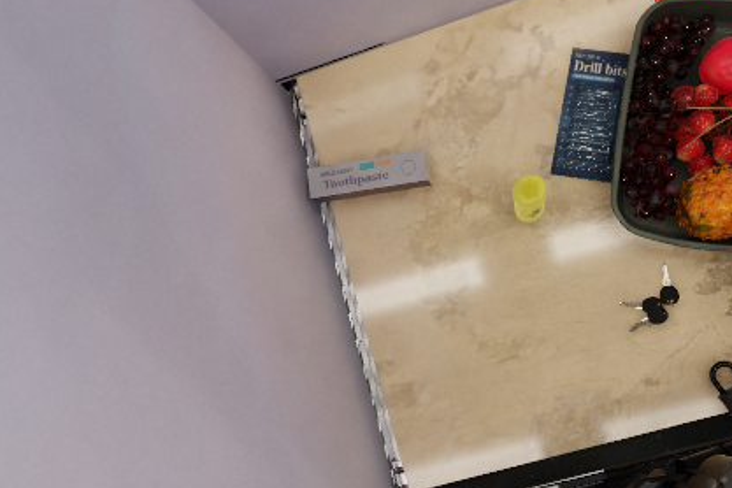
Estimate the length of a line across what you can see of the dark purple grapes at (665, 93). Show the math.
True size ≈ 29.3 cm
Edges: (639, 215), (682, 16)
Size in the image = sqrt((682 - 639)^2 + (215 - 16)^2) = 204 px
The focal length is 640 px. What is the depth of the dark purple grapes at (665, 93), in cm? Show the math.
Depth = focal length * true size / size in the image = 640 * 29.3 / 204 = 91.9 cm
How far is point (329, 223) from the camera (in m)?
1.099
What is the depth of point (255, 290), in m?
0.738
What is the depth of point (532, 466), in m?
1.000
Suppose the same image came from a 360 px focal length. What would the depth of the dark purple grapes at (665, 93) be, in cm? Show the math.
Depth = focal length * true size / size in the image = 360 * 29.3 / 204 = 51.7 cm
